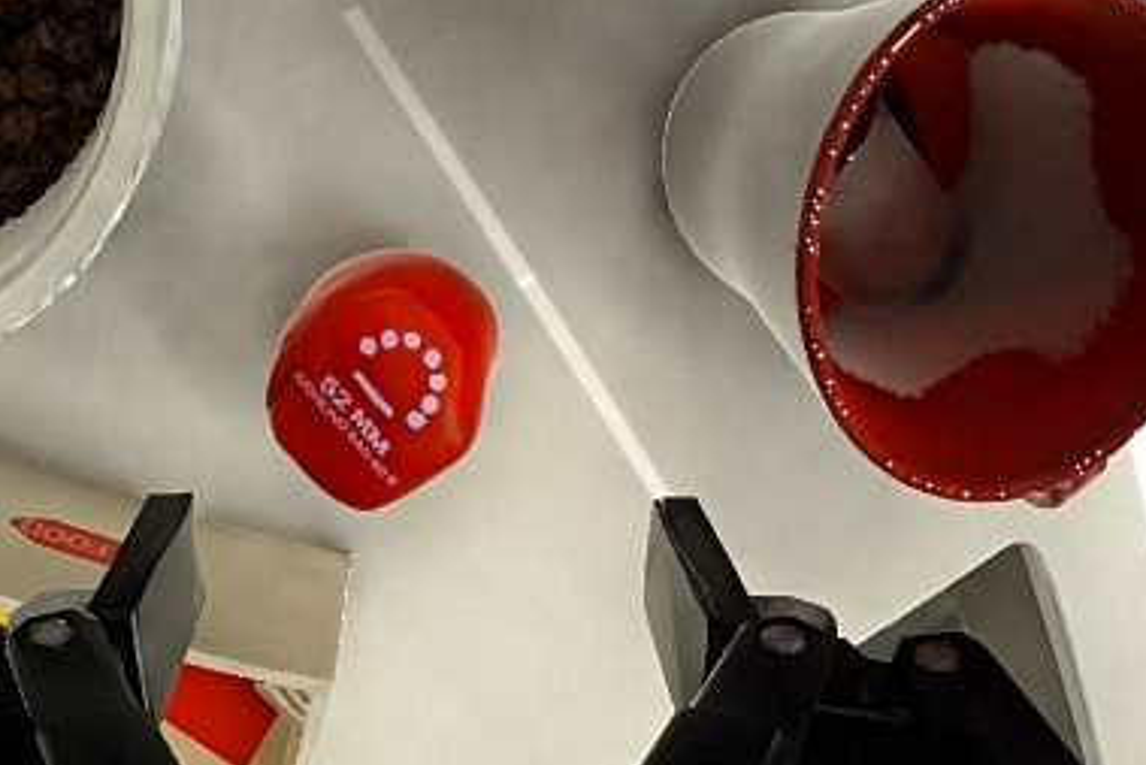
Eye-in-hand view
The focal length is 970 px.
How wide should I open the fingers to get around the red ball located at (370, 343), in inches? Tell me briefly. The width of the red ball located at (370, 343) is 2.3in.
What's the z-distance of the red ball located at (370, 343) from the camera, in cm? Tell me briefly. Along the camera's viewing axis, the red ball located at (370, 343) is 20.3cm out.
